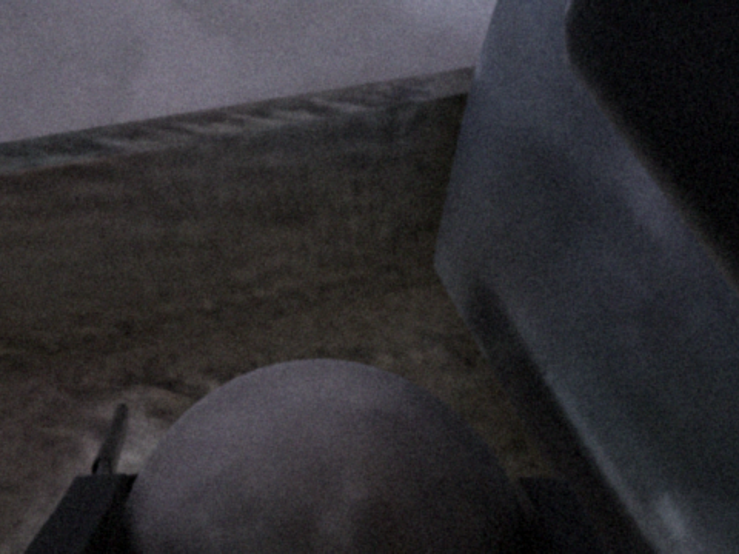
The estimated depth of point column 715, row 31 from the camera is 128 millimetres.
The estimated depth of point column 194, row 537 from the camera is 88 millimetres.
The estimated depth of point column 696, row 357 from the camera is 186 millimetres.
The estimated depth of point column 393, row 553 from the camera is 86 millimetres.
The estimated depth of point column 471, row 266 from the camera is 292 millimetres.
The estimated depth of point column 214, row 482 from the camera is 90 millimetres.
